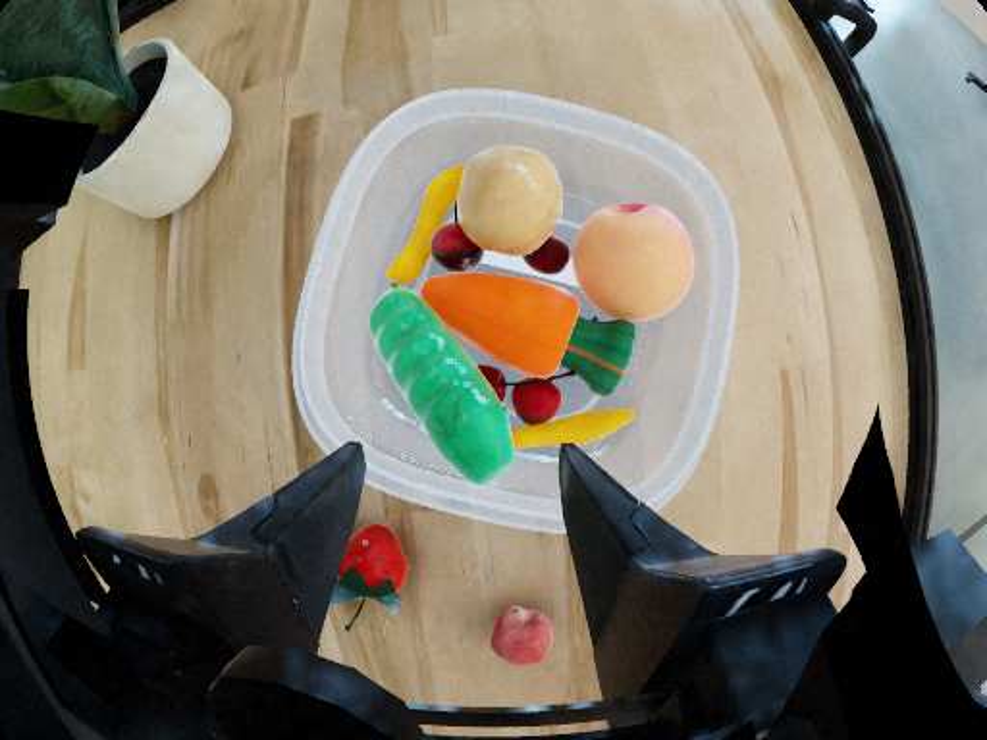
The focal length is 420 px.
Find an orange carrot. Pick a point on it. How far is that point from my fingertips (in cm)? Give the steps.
Where the fingertips would meet: pixel (460, 459), depth ≈ 11.8 cm
Orange carrot: pixel (538, 334), depth ≈ 15.7 cm
Forward = object depth - fingertip depth = 15.7 - 11.8 = 3.9 cm
Right of the fingertips ≈ 2.6 cm
Down from the fingertips ≈ -3.9 cm
Total distance = √(forward² + right² + down²) = √(3.9² + 2.6² + (-3.9)²) = 6.1 cm
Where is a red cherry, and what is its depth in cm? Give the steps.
Position in the image: (525, 409)
Edges: (513, 407), (562, 400)
Apparent size = √((562 - 513)² + (407 - 400)²) = 49 px
Physical size ≈ 2.2 cm
Depth = focal length · physical size / apparent size = 420 · 2.2 / 49 = 18.9 cm
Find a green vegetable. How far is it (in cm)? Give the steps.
Position in the image: (434, 361)
Edges: (409, 406), (474, 360)
Apparent size = √((474 - 409)² + (406 - 360)²) = 80 px
Physical size ≈ 2.9 cm
Depth = focal length · physical size / apparent size = 420 · 2.9 / 80 = 15.2 cm
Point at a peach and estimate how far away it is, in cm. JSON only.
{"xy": [648, 264], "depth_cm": 14.5}
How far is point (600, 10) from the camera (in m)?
0.204
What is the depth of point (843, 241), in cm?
20.2
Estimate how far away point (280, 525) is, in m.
0.072
